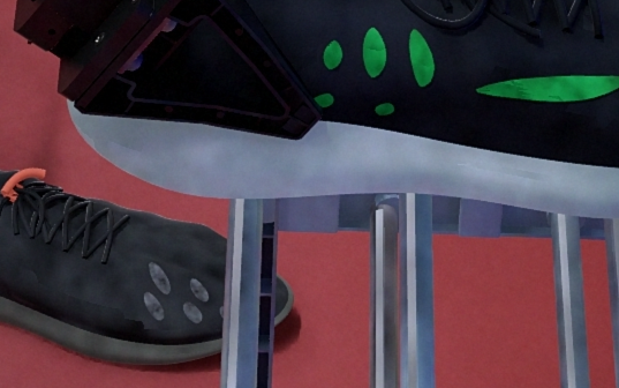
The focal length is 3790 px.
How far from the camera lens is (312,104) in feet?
4.178

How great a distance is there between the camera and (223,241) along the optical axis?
216.3 cm

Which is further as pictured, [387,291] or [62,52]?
[387,291]

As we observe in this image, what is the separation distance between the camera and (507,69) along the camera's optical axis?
1.273m

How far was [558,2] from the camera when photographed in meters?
1.286

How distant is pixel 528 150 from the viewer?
1283 mm

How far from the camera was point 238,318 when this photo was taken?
1332mm

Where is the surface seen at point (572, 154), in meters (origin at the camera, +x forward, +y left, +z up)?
(1.280, -0.088, 0.013)

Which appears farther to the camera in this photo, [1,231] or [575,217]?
[1,231]

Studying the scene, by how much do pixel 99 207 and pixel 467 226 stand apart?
1.776 feet

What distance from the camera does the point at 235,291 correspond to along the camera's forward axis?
1.343m

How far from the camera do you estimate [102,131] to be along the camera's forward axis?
1.296 metres

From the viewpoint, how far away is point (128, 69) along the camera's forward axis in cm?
124.9

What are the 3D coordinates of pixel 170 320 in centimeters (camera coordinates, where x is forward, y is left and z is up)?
(210.4, 7.7, -7.0)

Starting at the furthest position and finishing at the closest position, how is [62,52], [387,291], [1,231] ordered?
1. [1,231]
2. [387,291]
3. [62,52]

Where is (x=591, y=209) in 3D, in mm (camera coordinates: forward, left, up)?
(1286, -95, -5)

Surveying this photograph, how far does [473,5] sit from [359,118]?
0.054 metres

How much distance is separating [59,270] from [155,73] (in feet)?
2.776

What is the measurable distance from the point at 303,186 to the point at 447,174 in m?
0.049

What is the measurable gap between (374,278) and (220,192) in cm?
32.3

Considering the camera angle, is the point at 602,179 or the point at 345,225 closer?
the point at 602,179

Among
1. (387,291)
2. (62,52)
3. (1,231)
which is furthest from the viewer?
(1,231)
